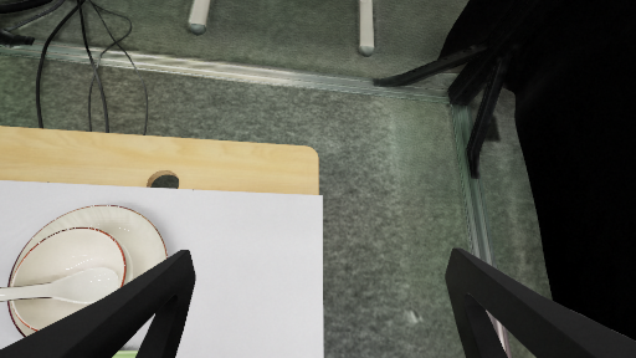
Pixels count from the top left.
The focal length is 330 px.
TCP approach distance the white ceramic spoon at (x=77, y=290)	19.5 cm
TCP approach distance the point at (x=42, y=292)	17.2 cm
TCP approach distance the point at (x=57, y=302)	18.5 cm
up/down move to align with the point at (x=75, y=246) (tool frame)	19.8 cm down
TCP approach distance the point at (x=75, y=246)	23.3 cm
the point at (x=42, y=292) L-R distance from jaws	31.0 cm to the left
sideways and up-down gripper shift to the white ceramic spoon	29.3 cm to the left, then 23.4 cm down
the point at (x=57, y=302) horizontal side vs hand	left
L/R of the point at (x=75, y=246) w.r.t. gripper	left
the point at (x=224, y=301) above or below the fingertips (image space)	below
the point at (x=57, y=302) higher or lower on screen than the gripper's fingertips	lower
